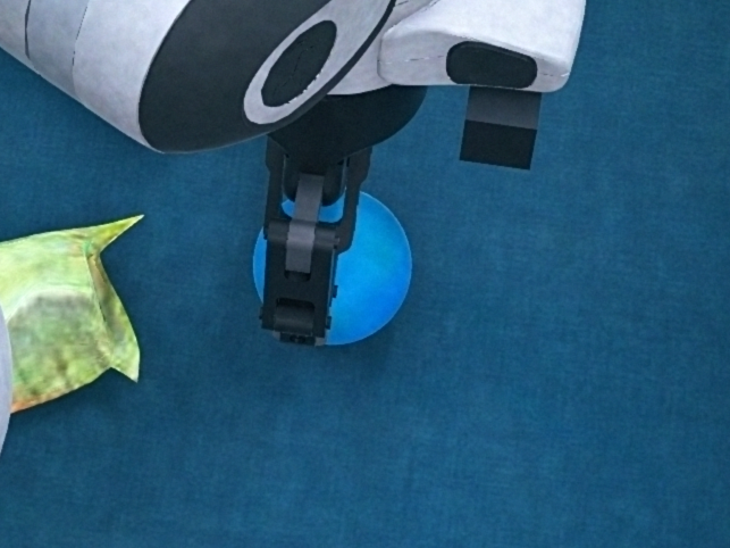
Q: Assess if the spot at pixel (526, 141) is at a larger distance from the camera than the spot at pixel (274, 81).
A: Yes.
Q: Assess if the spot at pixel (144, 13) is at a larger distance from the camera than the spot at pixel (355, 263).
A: No.
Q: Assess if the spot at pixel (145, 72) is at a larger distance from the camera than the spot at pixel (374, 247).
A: No.
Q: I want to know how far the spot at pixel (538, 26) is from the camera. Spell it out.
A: Eight hundred ninety-six millimetres.
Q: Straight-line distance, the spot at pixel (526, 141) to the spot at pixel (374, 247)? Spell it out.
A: One hundred fifty-eight millimetres.
